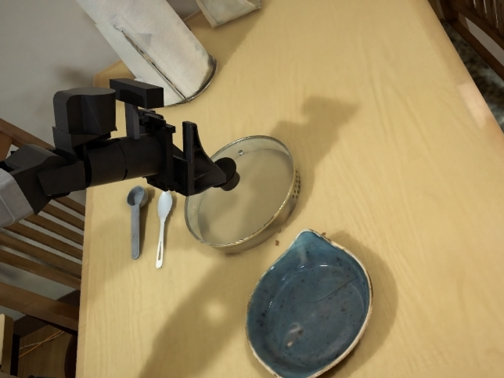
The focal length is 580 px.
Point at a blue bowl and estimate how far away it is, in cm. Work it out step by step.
Pixel: (288, 320)
Opposite edges: (261, 364), (356, 256)
Apparent size = sqrt((356 - 261)^2 + (364 - 256)^2) = 144 px
Actual size ≈ 18.4 cm
Depth = focal length * actual size / apparent size = 580 * 18.4 / 144 = 74.1 cm
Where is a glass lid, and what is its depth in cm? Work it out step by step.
Pixel: (246, 215)
Opposite edges: (212, 247), (279, 140)
Apparent size = sqrt((279 - 212)^2 + (247 - 140)^2) = 126 px
Actual size ≈ 20.2 cm
Depth = focal length * actual size / apparent size = 580 * 20.2 / 126 = 93.0 cm
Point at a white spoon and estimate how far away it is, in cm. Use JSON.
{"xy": [162, 204], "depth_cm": 103.2}
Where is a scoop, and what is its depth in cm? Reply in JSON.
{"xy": [134, 199], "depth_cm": 107.6}
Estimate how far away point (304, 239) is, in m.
0.79
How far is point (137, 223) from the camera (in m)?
1.03
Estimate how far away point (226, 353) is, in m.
0.81
